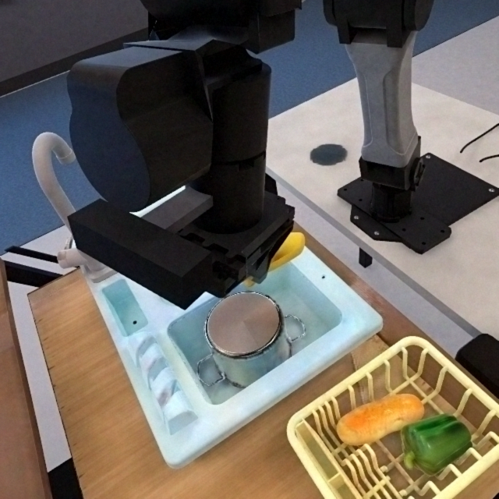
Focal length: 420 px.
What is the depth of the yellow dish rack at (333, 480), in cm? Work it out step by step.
Actual size: about 18.1 cm
Edge pixels: (320, 492), (476, 384)
Size in pixels = sqrt((476 - 320)^2 + (492 - 384)^2) = 190 px
Distance = focal length * actual size / size in pixels = 420 * 18.1 / 190 = 40.0 cm
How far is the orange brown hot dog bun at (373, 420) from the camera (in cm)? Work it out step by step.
Actual size: about 9.7 cm
Edge pixels: (337, 433), (423, 404)
Size in pixels = sqrt((423 - 337)^2 + (433 - 404)^2) = 91 px
Distance = focal length * actual size / size in pixels = 420 * 9.7 / 91 = 44.8 cm
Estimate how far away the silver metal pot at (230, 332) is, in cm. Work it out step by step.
Actual size: about 12.2 cm
Edge pixels: (211, 386), (275, 300)
Size in pixels = sqrt((275 - 211)^2 + (386 - 300)^2) = 107 px
Distance = focal length * actual size / size in pixels = 420 * 12.2 / 107 = 47.9 cm
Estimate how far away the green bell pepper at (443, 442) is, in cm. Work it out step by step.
Actual size: about 6.4 cm
Edge pixels: (403, 454), (470, 435)
Size in pixels = sqrt((470 - 403)^2 + (454 - 435)^2) = 70 px
Distance = focal length * actual size / size in pixels = 420 * 6.4 / 70 = 38.4 cm
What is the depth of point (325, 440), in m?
0.430
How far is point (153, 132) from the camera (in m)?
0.190
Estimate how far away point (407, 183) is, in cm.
60.4
